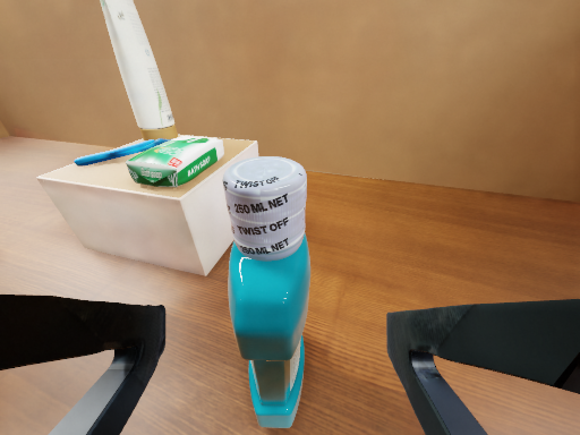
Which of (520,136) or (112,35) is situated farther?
(520,136)

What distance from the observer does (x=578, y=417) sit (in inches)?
6.35

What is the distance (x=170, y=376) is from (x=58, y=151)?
760 mm

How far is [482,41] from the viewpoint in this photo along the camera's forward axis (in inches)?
12.98

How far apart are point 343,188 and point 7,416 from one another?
458mm

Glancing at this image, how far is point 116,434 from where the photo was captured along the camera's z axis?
5.3 centimetres

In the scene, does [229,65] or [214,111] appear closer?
[229,65]

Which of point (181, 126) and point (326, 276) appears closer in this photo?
point (326, 276)

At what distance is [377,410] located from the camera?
0.165 m

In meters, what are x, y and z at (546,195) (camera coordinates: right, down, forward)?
(0.458, -0.039, 0.411)

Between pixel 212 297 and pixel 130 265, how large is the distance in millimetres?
121

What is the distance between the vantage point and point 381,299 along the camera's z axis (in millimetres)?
240

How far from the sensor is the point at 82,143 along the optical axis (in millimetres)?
677

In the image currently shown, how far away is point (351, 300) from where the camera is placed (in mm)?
239

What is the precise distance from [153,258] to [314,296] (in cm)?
19.3

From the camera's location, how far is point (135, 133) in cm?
60.0

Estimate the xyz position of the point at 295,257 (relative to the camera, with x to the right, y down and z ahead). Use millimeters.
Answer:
(2, 17, 97)
